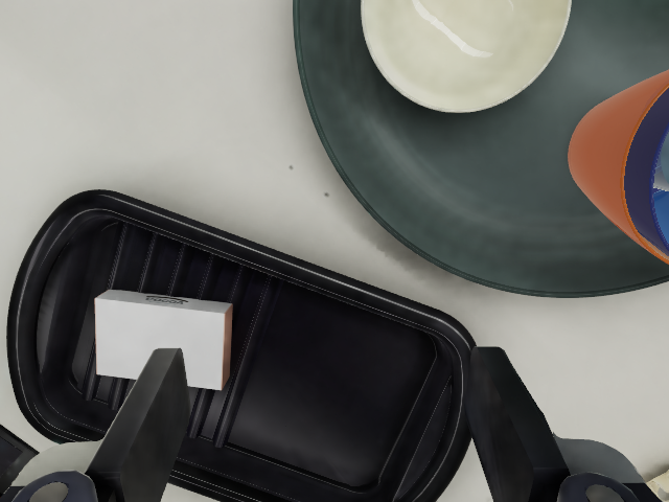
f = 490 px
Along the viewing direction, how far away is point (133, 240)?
273 millimeters
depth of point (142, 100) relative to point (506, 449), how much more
165 millimeters
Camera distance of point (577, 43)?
230 millimeters
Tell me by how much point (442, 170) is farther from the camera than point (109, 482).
169 millimeters
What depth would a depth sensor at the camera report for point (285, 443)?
300 millimeters
